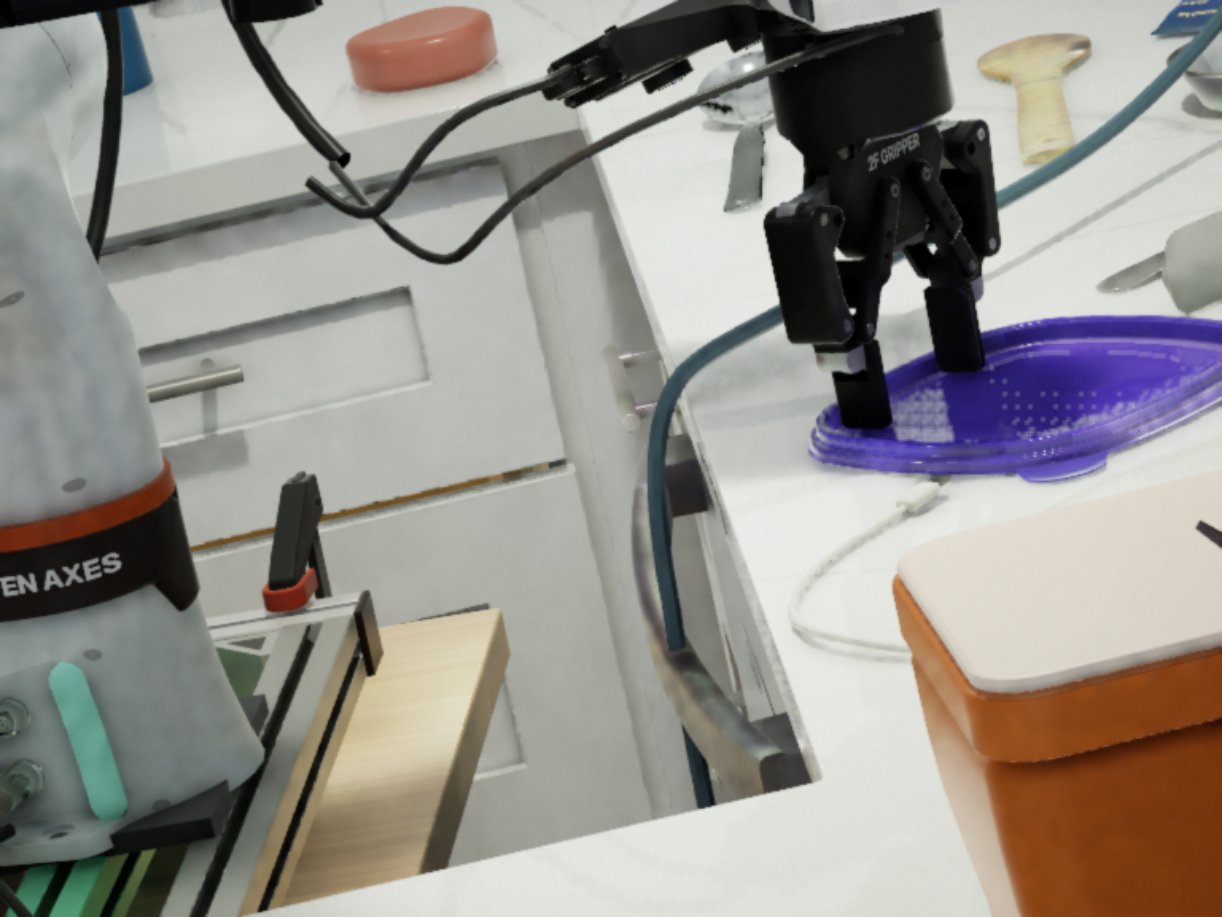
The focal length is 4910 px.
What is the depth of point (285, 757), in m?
2.318
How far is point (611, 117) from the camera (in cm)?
278.8
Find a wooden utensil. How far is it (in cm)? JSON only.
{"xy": [1044, 72], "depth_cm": 262.4}
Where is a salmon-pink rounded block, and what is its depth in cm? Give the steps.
Pixel: (403, 61)
Opposite edges: (348, 66), (494, 33)
Apparent size = √((494 − 348)² + (66 − 33)²) = 150 px
Physical size ≈ 9.2 cm
Distance = focal length × physical size / apparent size = 4910 × 9.2 / 150 = 301.1 cm
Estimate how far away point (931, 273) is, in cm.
208.0
